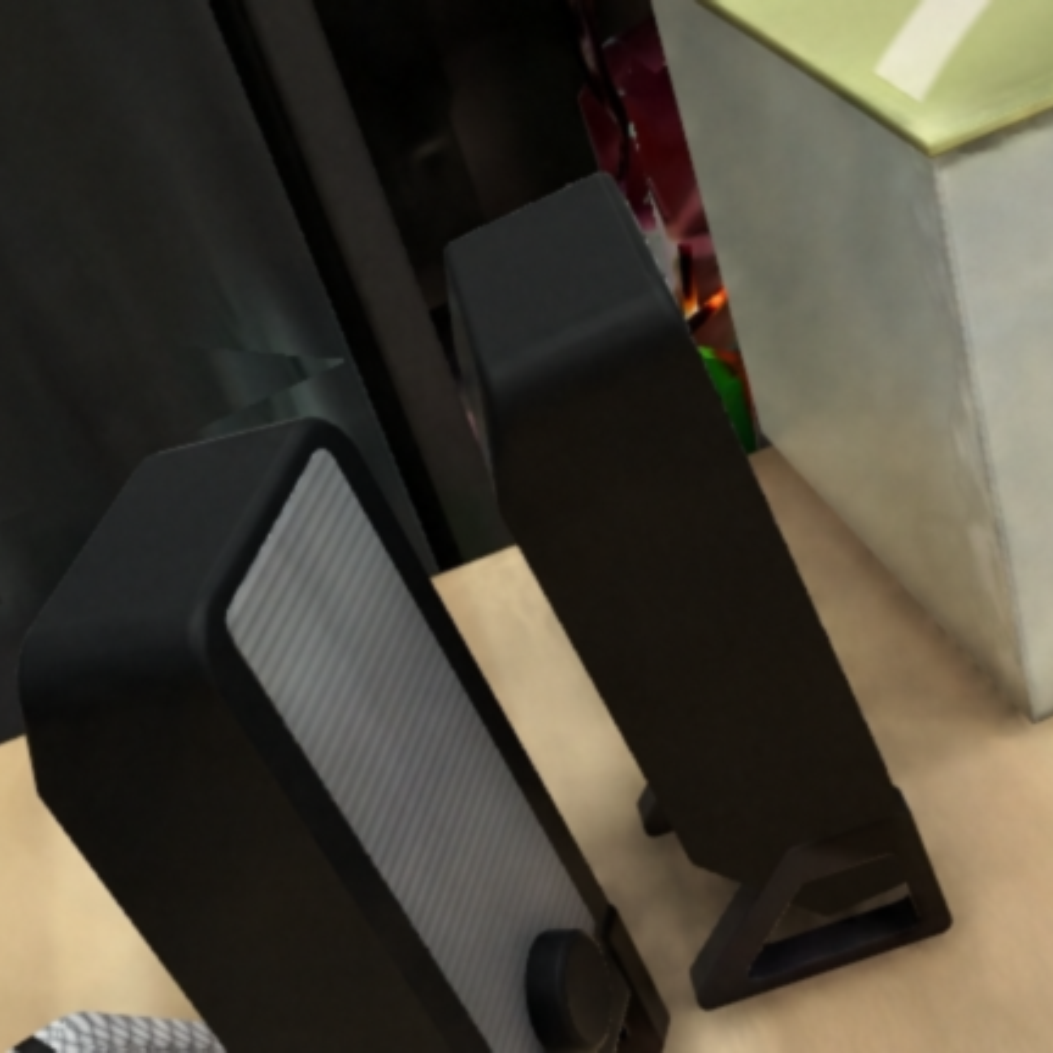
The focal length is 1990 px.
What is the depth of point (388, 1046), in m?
0.347
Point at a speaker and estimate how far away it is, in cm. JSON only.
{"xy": [754, 676], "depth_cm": 38.5}
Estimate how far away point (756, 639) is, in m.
0.380
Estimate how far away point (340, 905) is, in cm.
32.6
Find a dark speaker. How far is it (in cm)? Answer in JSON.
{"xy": [242, 761], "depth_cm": 31.0}
